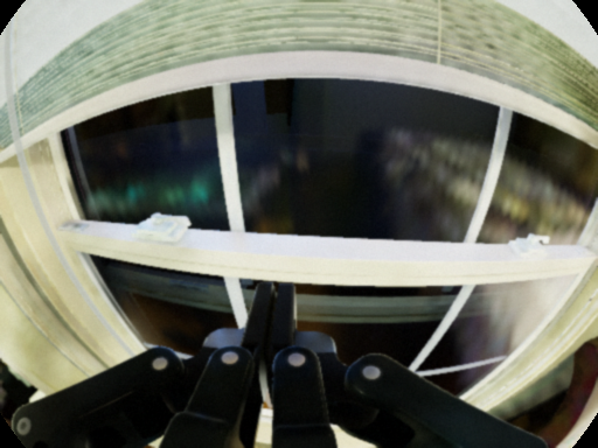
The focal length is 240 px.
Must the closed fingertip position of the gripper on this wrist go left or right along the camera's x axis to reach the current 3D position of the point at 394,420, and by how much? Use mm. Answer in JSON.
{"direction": "right", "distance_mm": 36}

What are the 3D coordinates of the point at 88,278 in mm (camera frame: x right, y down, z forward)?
(-328, 84, 272)

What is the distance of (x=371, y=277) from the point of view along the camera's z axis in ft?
0.687

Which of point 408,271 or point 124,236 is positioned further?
point 124,236

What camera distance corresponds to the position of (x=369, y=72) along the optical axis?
8.1 centimetres

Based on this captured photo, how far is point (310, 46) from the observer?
0.312 ft

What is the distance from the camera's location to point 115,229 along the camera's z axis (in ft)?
0.768

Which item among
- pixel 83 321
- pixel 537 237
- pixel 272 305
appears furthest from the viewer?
pixel 83 321

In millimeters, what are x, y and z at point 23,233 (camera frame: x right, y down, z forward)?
(-389, 14, 184)

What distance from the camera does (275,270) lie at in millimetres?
214

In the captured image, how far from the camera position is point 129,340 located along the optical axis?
0.369 m

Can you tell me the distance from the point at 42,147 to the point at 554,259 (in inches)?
27.13

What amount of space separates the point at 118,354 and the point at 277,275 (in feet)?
1.516

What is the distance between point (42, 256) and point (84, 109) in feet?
1.025

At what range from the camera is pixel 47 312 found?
274 mm

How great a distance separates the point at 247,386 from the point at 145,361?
2.9cm

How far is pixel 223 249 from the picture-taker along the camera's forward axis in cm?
21.1

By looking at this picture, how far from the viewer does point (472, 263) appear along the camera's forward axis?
0.193 m

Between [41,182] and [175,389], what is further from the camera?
[41,182]

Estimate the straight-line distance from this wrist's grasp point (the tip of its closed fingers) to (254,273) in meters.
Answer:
0.123

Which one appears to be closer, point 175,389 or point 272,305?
point 175,389

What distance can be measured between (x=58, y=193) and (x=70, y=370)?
1.475ft

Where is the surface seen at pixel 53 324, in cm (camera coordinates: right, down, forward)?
(-50.0, 20.5, 28.2)

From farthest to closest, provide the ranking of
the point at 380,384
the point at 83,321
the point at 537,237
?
the point at 83,321
the point at 537,237
the point at 380,384

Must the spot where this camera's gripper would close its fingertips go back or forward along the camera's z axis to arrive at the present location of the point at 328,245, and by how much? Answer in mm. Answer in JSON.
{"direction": "forward", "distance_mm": 116}

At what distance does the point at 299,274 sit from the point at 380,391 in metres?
0.172

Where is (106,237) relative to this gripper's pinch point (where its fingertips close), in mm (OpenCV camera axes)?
(-212, -18, 118)
